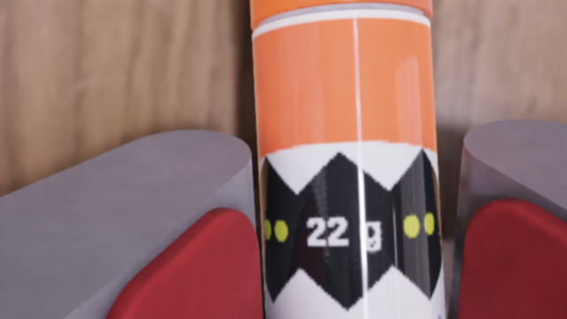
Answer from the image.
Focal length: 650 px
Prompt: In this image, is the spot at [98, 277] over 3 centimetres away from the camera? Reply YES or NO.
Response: YES

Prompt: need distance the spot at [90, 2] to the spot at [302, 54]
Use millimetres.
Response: 59 millimetres

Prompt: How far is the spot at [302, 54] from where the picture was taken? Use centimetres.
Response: 8.7 centimetres

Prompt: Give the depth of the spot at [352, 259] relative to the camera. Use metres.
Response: 0.085 metres

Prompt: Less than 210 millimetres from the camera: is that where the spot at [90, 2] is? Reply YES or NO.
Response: YES

